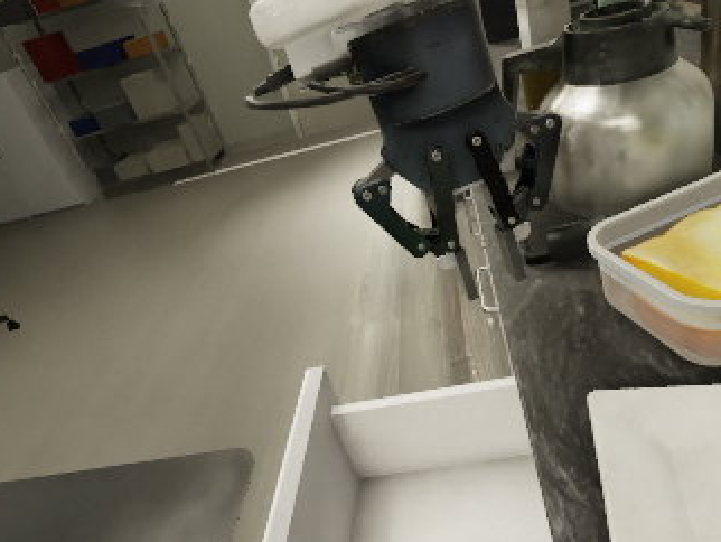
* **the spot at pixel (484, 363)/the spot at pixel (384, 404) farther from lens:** the spot at pixel (484, 363)
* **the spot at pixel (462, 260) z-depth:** 34 cm
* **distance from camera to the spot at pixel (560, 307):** 43 cm
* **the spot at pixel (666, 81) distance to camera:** 44 cm
